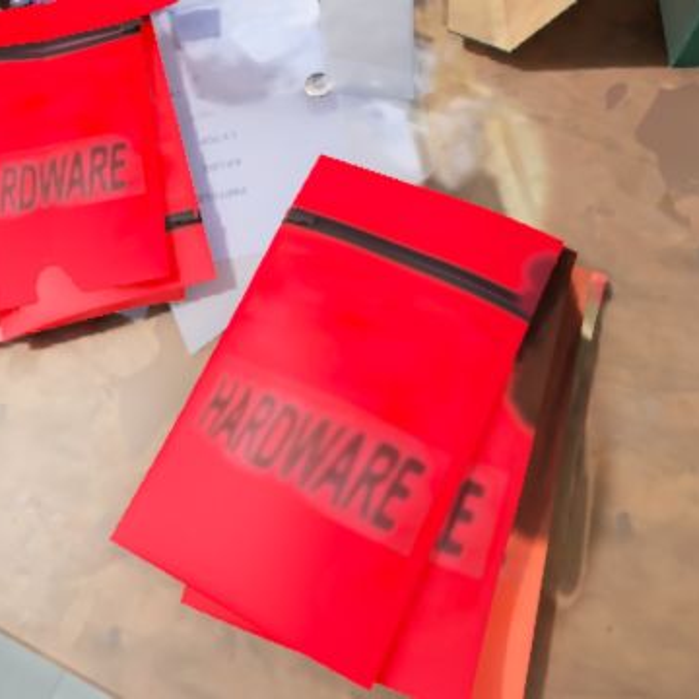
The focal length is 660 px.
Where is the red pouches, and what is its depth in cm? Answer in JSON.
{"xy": [385, 352], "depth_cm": 27.2}
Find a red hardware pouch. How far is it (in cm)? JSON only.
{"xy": [76, 115], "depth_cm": 37.1}
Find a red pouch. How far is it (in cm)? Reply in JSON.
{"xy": [468, 562], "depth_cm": 25.9}
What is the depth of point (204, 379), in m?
0.289
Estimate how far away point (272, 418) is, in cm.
27.1
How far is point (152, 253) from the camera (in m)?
0.341
